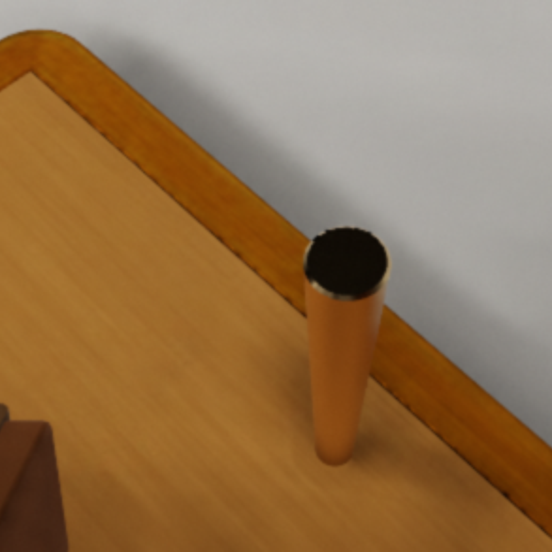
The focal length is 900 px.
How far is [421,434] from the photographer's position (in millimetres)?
111

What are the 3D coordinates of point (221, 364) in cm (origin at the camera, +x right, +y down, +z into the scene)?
(-0.7, 1.2, 11.7)

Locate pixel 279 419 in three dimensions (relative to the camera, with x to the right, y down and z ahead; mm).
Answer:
(0, 18, 113)

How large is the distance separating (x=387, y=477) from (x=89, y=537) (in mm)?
36

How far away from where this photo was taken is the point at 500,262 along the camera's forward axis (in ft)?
0.427

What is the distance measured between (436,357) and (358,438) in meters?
0.015

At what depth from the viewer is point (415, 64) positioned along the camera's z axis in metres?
0.139

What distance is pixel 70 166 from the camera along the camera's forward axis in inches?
5.31

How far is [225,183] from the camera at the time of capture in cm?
13.2

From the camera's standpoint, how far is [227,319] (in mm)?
121

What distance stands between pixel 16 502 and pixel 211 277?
0.230 ft

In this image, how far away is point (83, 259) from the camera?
0.415 ft

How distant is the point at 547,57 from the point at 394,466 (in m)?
0.062

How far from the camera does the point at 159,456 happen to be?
0.111 m

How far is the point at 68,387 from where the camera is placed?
0.116 metres

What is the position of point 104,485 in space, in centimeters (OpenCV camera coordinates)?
(-2.1, 2.6, 10.9)
